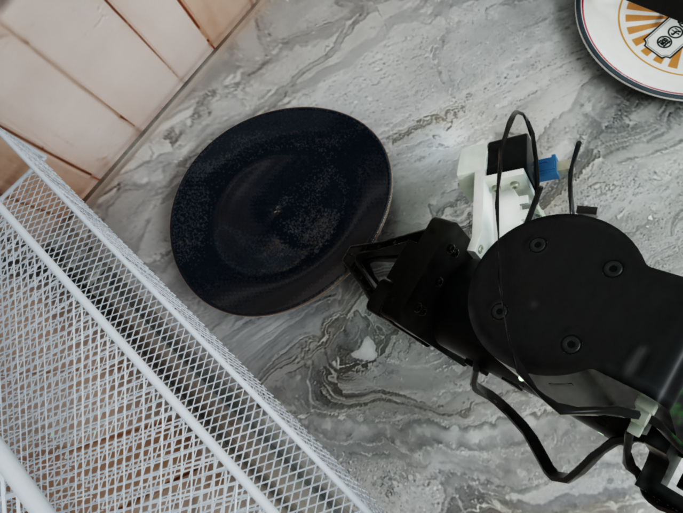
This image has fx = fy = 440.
What's the range from the camera to the dark plate near [300, 173]? 37.4 cm.
Taking depth into account, what's the distance between the point at [209, 105] and the dark plate near [300, 173]? 14.6 cm.
Which is the more distant of the point at [353, 317] and the point at [209, 105]? The point at [209, 105].
Estimate the camera's range to the point at [150, 108]. 46.9 cm.
Depth of the point at [495, 87] from the viewer? 39.6 cm.
How far off is the point at [203, 286] from whoever took this picture? 37.2 cm.
Please report the distance between the lens and the point at [368, 486]. 34.8 cm.
